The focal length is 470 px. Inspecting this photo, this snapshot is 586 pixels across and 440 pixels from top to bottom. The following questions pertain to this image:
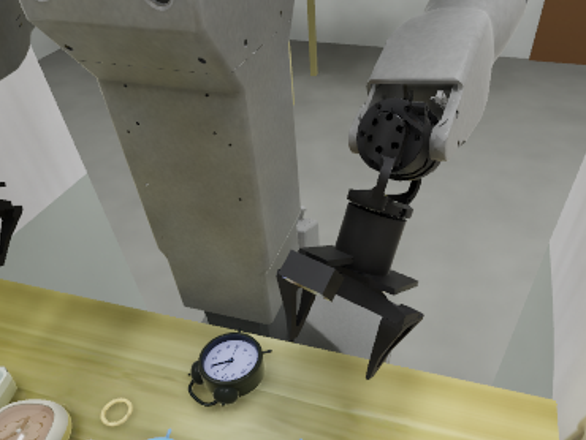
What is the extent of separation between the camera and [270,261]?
2.239ft

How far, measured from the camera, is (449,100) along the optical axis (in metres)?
0.41

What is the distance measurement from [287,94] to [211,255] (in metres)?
0.25

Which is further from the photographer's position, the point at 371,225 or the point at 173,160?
the point at 173,160

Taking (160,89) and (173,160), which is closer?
(160,89)

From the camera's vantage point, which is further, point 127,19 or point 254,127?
point 254,127

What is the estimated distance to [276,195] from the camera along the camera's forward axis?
2.192 ft

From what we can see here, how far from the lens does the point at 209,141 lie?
578 millimetres

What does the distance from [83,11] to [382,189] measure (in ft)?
1.02

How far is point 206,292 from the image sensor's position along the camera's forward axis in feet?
2.50

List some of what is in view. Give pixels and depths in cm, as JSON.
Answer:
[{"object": "black round alarm clock", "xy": [216, 364], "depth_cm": 62.1}]

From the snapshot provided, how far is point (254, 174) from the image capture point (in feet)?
1.94

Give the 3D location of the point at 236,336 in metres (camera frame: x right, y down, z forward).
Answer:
(-0.078, 0.167, 0.657)

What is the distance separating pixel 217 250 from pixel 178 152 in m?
0.16

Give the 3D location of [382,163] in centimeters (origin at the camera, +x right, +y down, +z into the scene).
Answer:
(7.5, -4.5, 39.1)

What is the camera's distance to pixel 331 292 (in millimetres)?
361

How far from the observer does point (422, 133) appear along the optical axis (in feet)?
1.27

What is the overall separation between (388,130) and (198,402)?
16.82 inches
